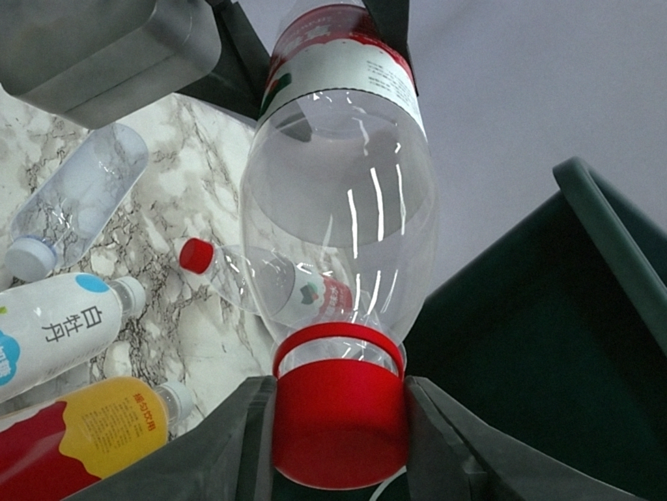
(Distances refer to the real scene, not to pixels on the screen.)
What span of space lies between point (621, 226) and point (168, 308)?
0.386 meters

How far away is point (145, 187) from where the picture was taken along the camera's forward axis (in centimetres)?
59.2

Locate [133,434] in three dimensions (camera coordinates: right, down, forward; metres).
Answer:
(-0.120, 0.111, 0.356)

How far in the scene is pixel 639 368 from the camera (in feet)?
0.785

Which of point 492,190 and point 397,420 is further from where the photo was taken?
point 492,190

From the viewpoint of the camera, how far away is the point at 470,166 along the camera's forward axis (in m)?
0.739

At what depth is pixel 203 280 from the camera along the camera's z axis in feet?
1.886

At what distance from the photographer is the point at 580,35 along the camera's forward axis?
0.682 meters

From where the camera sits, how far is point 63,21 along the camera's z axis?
11.9 centimetres

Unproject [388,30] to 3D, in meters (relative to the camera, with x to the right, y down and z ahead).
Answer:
(0.020, -0.081, 0.217)

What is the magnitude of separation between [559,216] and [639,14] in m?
0.488

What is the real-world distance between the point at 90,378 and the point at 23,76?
0.352m

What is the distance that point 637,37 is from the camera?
0.635 metres

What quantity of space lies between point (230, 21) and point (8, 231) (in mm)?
302

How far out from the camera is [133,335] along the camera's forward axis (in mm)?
478

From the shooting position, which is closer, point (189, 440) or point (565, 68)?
point (189, 440)

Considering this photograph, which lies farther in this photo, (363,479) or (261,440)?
(363,479)

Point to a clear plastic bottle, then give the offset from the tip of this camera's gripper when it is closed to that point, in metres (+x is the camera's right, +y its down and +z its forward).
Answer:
(66, 211), offset (-0.194, -0.054, 0.301)
